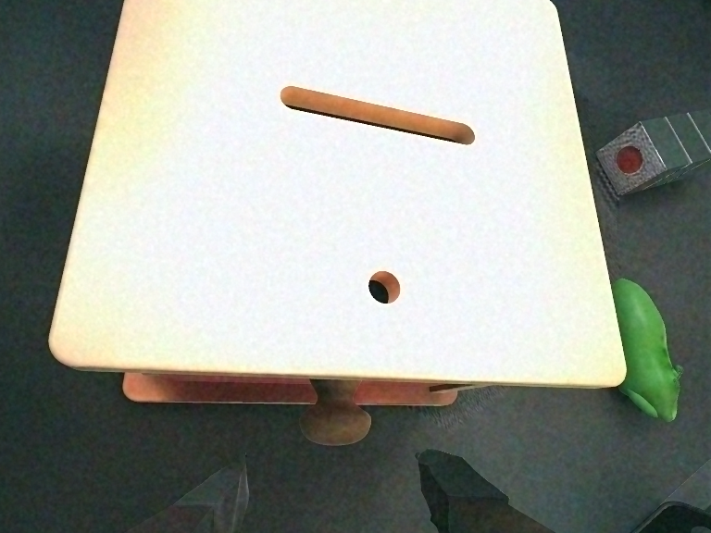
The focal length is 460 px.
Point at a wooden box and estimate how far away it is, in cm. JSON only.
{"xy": [210, 200], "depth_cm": 11.1}
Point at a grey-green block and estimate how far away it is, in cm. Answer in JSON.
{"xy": [686, 142], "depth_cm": 29.9}
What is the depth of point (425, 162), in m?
0.136
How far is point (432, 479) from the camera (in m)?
0.121
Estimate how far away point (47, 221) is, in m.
0.199
